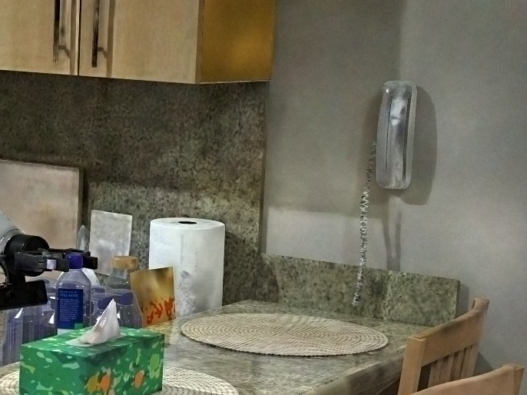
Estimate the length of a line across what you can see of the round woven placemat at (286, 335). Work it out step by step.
True size ≈ 39.7 cm
Edge pixels: (180, 329), (388, 341)
Size in pixels = √((388 - 180)² + (341 - 329)²) = 208 px
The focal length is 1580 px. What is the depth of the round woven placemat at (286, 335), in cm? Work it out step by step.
Depth = focal length × true size / size in pixels = 1580 × 39.7 / 208 = 301.6 cm
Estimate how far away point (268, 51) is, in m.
3.297
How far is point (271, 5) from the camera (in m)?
3.282
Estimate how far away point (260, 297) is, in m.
3.392
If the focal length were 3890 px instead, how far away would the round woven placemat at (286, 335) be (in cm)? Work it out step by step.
Depth = focal length × true size / size in pixels = 3890 × 39.7 / 208 = 742.5 cm
